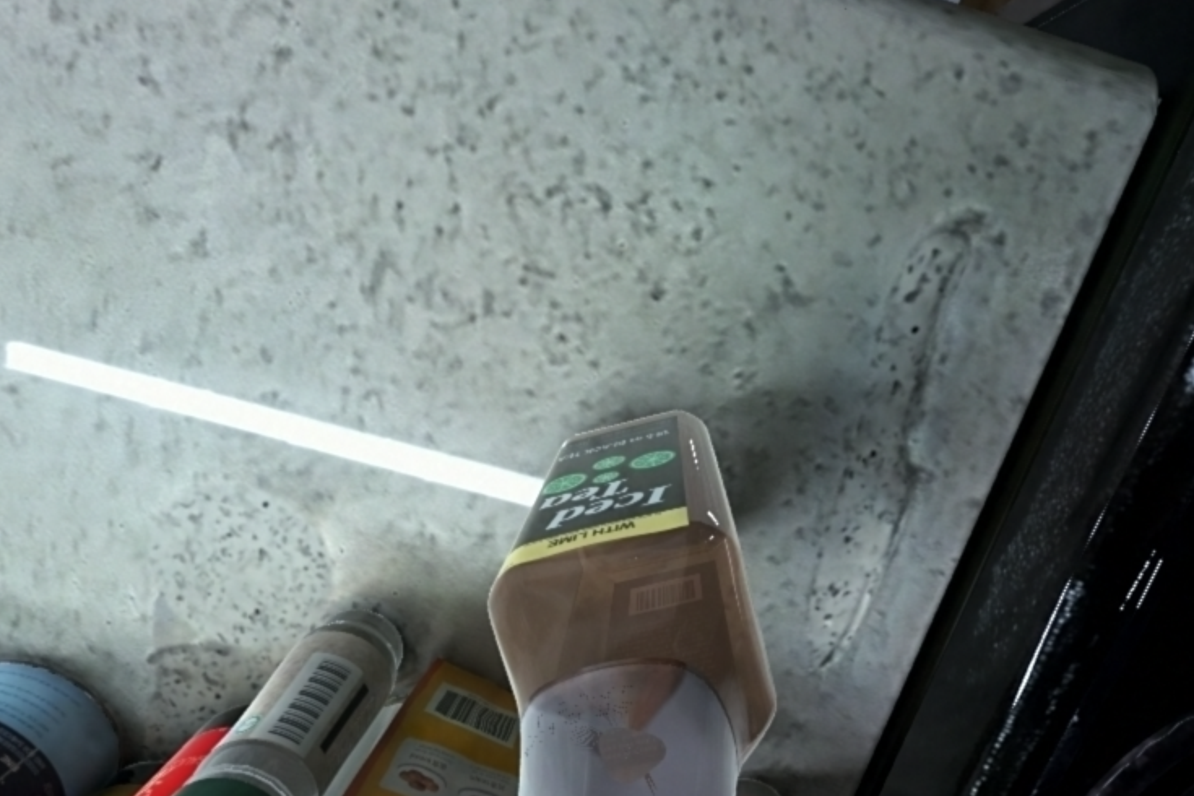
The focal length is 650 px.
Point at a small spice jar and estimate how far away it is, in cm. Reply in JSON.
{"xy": [319, 673], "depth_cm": 24.5}
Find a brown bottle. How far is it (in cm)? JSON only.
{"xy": [624, 681], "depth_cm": 12.0}
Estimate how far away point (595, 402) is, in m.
0.268
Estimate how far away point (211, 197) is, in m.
0.247
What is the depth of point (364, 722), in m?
0.251
